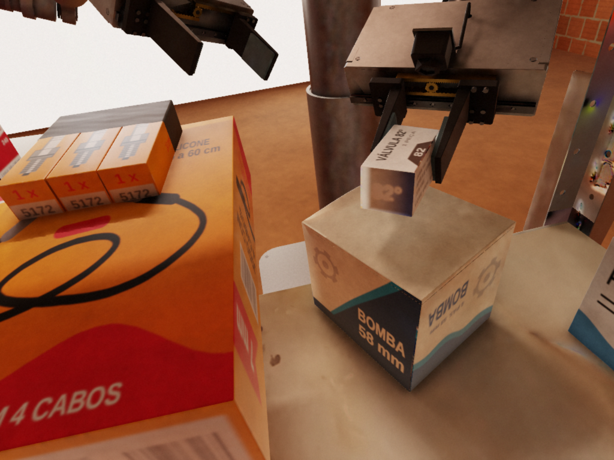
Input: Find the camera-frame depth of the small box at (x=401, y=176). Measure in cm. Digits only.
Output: 23.0
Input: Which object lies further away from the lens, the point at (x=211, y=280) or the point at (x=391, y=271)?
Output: point at (x=391, y=271)
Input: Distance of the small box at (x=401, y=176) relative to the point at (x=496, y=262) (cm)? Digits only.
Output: 11.5
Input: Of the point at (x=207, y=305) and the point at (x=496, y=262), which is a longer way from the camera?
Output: point at (x=496, y=262)
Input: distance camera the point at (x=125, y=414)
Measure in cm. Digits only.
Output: 10.1
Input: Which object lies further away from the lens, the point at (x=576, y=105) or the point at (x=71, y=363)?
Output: point at (x=576, y=105)
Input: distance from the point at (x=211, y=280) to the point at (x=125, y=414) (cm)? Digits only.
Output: 5.0
